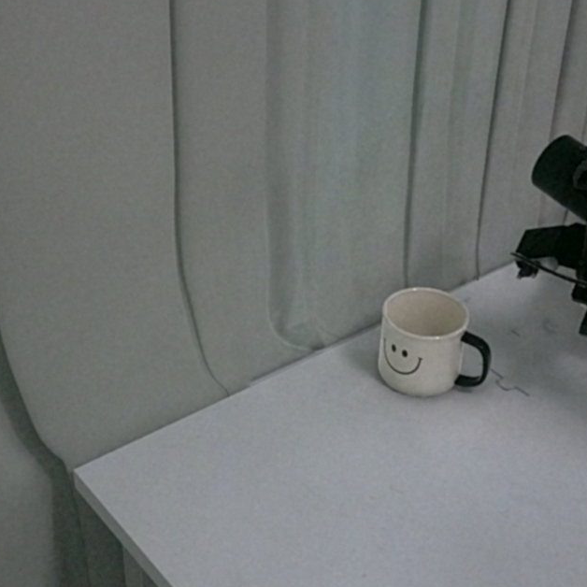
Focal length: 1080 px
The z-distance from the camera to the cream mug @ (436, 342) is 113.0 centimeters.
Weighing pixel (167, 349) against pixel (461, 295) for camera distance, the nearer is pixel (167, 349).
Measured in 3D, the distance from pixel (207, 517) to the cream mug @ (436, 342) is 30.1 centimeters.
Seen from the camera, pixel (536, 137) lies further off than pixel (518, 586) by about 34.1 centimeters.
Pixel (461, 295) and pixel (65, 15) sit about 67.0 centimeters from each other.
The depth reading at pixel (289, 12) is 97.2 centimeters.
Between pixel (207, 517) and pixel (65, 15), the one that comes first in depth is pixel (65, 15).
